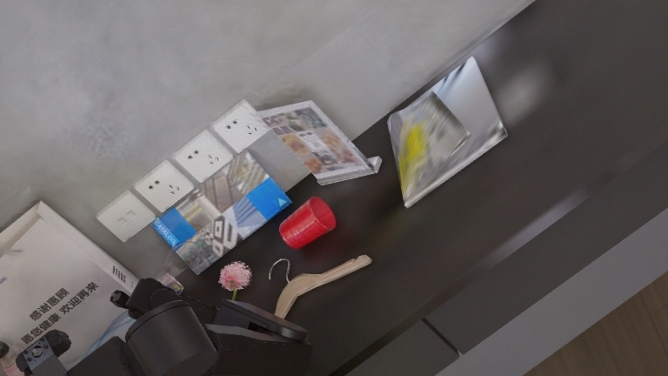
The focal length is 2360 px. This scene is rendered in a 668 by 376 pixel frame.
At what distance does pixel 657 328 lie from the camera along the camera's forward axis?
497.1 cm

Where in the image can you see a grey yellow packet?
(463,96)

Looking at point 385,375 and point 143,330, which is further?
point 385,375

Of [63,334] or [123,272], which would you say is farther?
[123,272]

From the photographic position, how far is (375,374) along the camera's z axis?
170.66 inches

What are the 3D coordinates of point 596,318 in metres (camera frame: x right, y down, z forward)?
(0.567, 0.283, 5.103)

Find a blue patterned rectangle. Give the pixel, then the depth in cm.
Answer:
(204, 212), 474.2 cm

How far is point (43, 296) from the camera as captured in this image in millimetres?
4674

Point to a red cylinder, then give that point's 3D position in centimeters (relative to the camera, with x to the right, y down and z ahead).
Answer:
[318,223], at (-2.9, 6.8, 453.6)

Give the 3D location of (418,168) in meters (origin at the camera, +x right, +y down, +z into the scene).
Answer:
(0.160, -0.037, 4.451)

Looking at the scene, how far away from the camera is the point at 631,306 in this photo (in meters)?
5.066

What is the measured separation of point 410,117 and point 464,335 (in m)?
0.478

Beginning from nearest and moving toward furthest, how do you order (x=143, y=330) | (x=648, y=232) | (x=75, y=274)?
(x=143, y=330), (x=75, y=274), (x=648, y=232)

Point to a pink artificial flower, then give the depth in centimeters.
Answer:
(237, 270), 463.2 centimeters

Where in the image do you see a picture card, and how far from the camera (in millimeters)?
(286,122), 4576 millimeters

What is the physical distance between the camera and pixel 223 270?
4652 mm

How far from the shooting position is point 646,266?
5.048 metres

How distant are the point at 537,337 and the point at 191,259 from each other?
81.6cm

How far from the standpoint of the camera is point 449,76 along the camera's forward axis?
4.633m

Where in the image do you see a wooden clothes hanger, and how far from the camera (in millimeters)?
[297, 289], 4513 millimeters

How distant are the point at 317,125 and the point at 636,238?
84.2 cm

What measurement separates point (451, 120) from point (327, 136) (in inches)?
10.41

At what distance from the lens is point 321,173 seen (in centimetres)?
467.7
